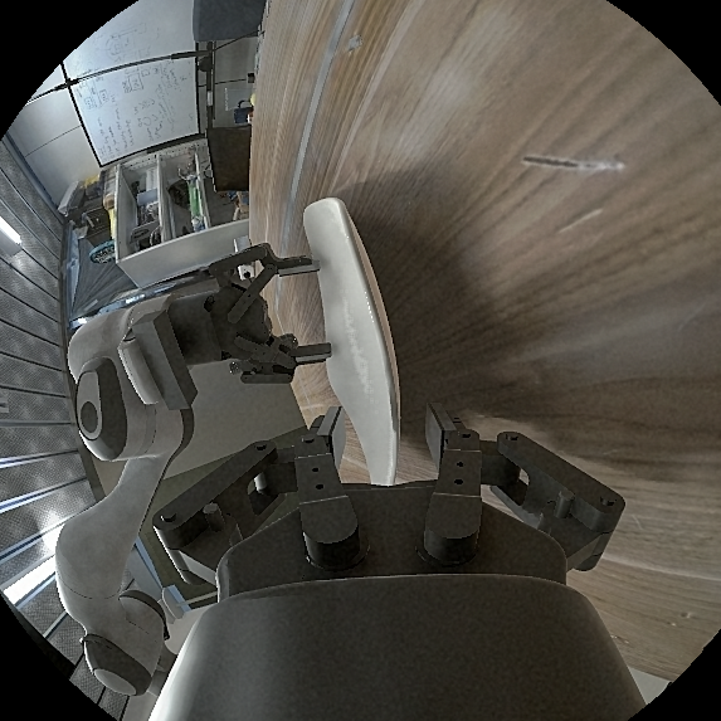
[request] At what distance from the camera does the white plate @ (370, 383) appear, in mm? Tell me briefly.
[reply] Roughly 236 mm from the viewpoint.
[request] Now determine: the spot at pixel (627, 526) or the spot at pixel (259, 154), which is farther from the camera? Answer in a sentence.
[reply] It would be the spot at pixel (259, 154).
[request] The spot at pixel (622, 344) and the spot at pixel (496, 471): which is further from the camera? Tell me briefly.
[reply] The spot at pixel (496, 471), by depth.
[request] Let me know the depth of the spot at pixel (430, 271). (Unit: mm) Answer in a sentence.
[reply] It's 154 mm away.
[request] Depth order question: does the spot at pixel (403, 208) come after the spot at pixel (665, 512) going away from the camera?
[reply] Yes
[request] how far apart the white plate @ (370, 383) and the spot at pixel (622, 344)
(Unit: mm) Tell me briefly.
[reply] roughly 183 mm
